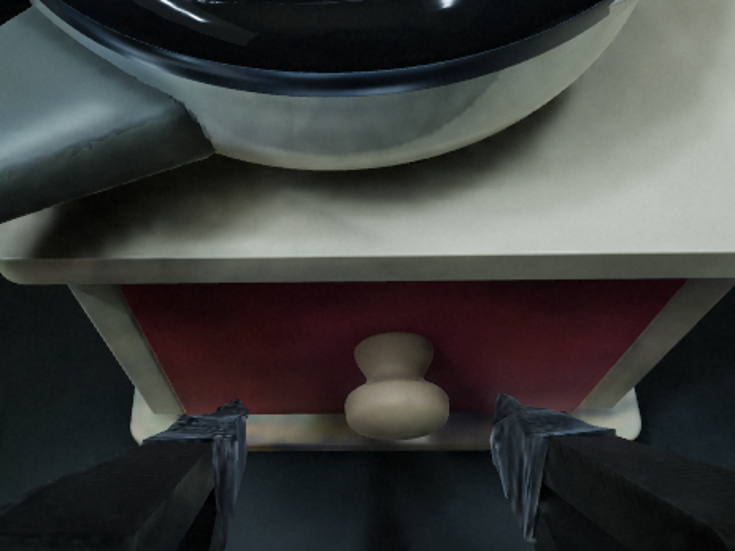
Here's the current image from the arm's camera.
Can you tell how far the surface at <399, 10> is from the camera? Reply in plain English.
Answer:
Depth: 9.6 cm.
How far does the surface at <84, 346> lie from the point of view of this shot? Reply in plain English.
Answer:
Roughly 23.1 cm.
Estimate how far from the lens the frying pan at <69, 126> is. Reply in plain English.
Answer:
9.9 cm or so.
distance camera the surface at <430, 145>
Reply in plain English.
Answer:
11.4 cm.
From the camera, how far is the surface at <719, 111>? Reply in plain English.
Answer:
Depth: 14.2 cm.
